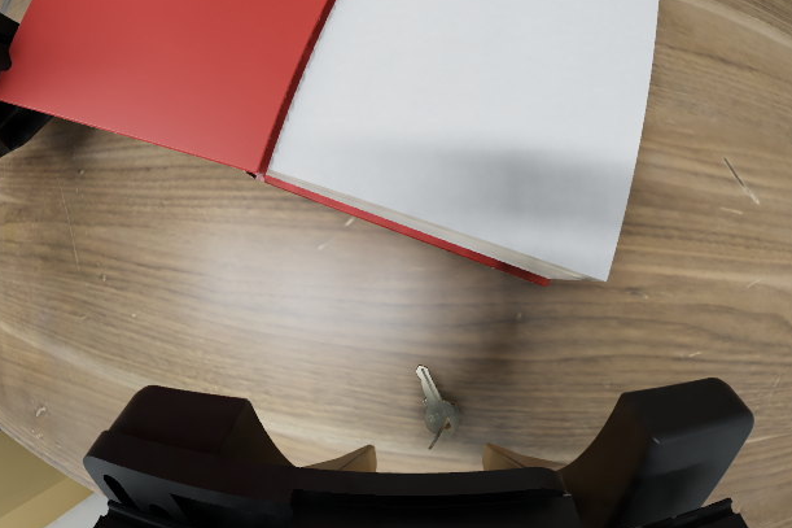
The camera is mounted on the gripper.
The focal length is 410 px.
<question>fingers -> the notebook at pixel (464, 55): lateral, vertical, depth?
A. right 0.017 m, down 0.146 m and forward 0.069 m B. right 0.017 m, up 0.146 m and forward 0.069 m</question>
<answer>B.</answer>
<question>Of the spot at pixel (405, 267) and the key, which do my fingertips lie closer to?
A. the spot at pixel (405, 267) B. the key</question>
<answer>B.</answer>
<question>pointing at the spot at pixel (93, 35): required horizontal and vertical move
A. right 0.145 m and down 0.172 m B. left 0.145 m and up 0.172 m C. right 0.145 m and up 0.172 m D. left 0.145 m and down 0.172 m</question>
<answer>B.</answer>
